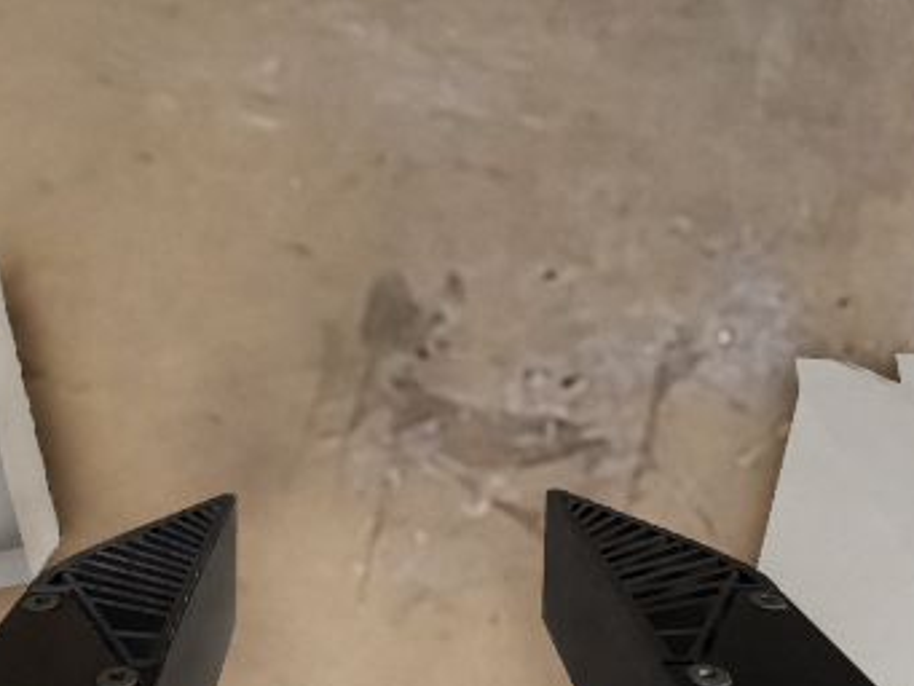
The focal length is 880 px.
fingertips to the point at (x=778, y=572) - 9.4 cm
